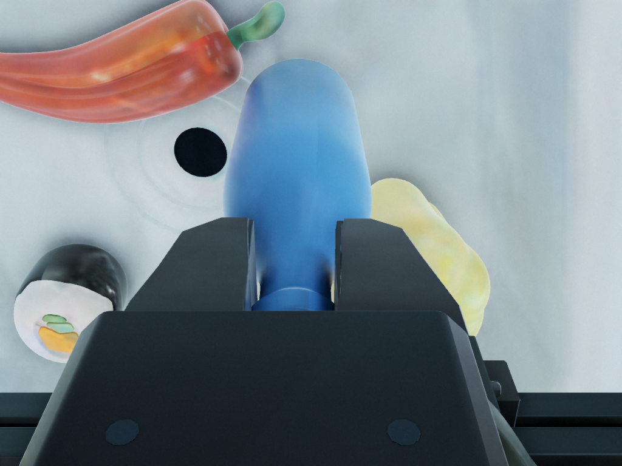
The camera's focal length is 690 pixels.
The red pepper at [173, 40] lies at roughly 18 centimeters from the camera.
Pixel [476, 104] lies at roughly 22 centimeters from the camera.
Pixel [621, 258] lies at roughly 18 centimeters from the camera.
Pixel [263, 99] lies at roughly 16 centimeters from the camera.
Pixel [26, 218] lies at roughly 24 centimeters from the camera.
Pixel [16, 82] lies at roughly 20 centimeters from the camera.
